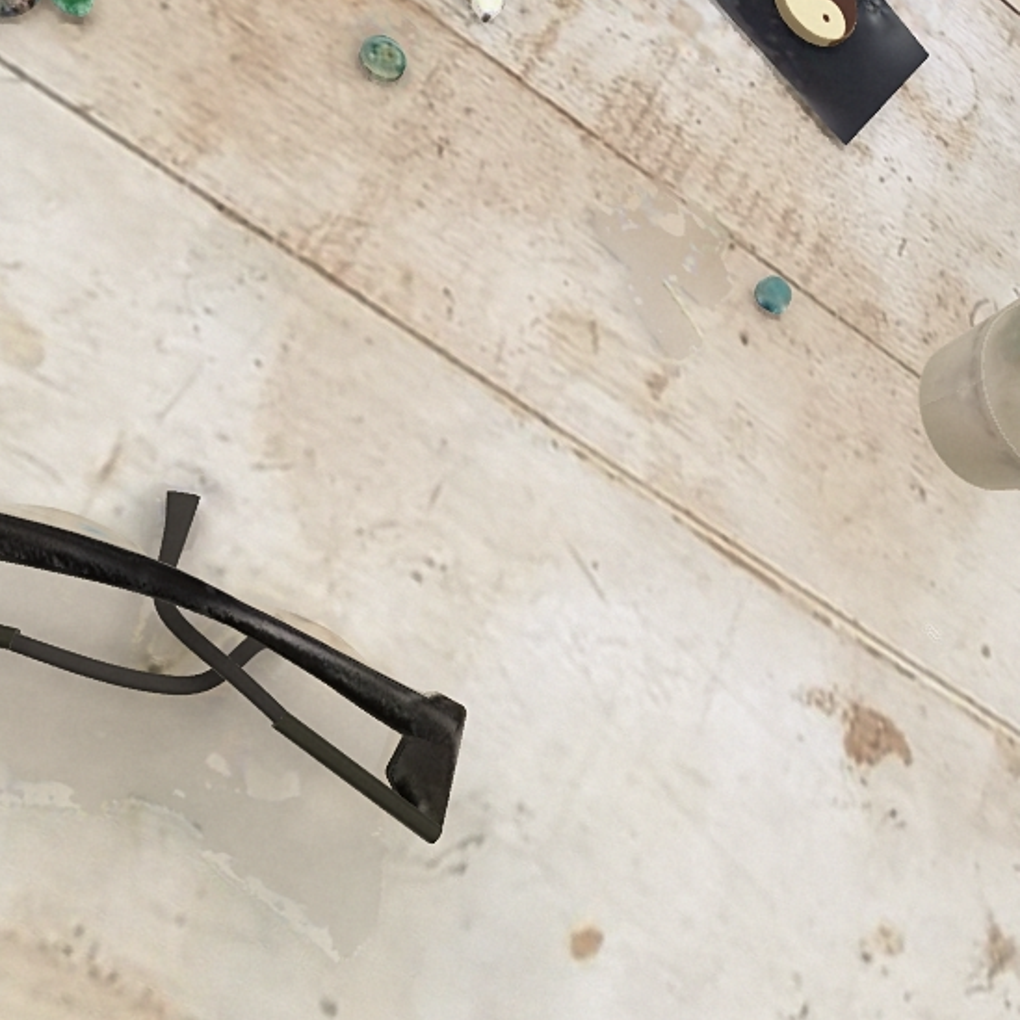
The breadth of the small green round stone near (381, 60) is about 17 mm.
